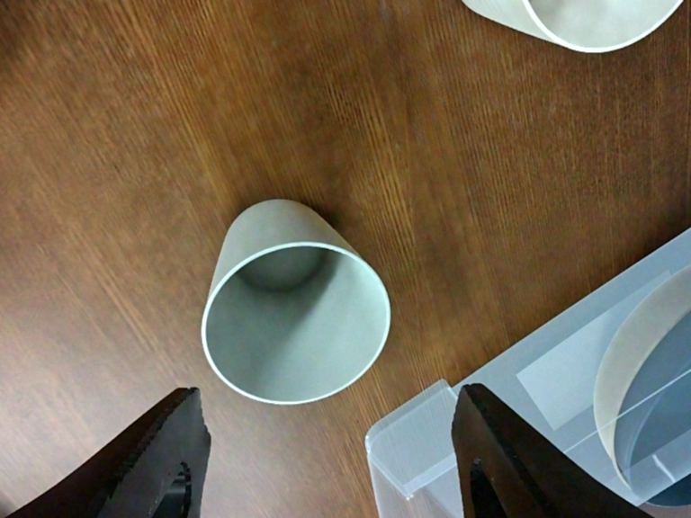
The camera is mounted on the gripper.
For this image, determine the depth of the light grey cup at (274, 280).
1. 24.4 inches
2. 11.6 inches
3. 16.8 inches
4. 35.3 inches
2.
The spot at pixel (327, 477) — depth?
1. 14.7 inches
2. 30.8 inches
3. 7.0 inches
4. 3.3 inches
1.
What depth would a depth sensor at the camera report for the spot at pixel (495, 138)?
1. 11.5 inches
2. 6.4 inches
1.
